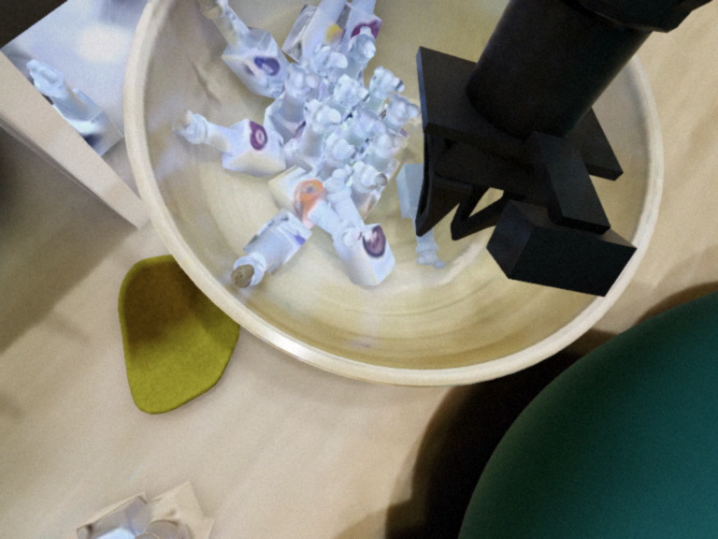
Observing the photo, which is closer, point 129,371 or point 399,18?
point 129,371

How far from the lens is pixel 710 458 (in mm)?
105

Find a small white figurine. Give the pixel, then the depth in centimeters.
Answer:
(380, 264), 26.9 centimeters

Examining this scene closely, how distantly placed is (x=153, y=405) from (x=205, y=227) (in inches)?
4.38

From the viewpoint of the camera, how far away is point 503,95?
186 millimetres

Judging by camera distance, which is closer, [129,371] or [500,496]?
[500,496]

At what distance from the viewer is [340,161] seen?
24.5 cm

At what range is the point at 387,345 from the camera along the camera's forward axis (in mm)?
236

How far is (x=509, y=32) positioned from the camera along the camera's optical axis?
0.174 metres

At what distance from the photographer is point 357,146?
27.2cm

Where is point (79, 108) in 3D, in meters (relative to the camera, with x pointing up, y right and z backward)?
(0.099, -0.171, -0.256)

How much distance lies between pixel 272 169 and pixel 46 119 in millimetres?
125

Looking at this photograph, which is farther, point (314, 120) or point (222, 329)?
point (222, 329)

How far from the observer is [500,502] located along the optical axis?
0.164 m

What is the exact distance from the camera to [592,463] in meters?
0.133

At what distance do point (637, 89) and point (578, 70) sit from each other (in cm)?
11.0

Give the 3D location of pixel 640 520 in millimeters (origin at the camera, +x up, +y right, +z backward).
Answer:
(-64, 72, -107)

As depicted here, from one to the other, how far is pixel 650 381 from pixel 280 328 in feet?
0.470
